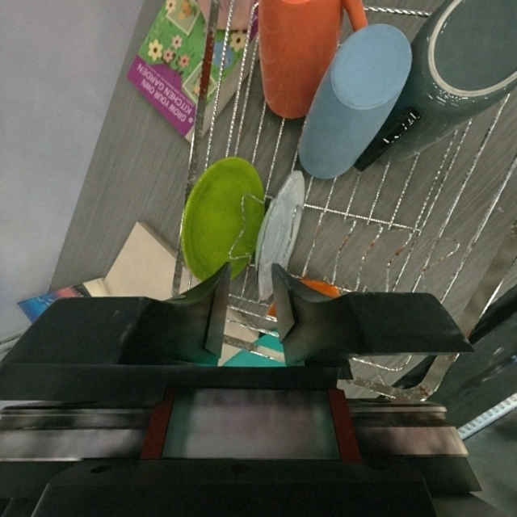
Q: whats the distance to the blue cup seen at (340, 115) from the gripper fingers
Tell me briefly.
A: Approximately 13.5 centimetres.
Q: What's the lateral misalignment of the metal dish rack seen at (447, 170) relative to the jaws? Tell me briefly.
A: 24.4 centimetres to the right, more or less.
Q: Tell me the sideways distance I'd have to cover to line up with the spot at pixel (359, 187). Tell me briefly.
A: Close to 16.3 centimetres to the right.
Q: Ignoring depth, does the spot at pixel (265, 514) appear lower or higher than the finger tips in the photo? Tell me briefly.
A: The spot at pixel (265, 514) is lower in the photo.
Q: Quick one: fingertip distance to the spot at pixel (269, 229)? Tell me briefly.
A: approx 5.1 centimetres
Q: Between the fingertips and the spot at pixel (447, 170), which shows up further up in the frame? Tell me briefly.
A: In the frame, the spot at pixel (447, 170) appears further up.
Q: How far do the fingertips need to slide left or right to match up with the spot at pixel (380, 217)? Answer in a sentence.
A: That's 19.6 centimetres to the right.
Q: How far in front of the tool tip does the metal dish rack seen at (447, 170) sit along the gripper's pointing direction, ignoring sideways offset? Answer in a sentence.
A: I'd say 12.2 centimetres.
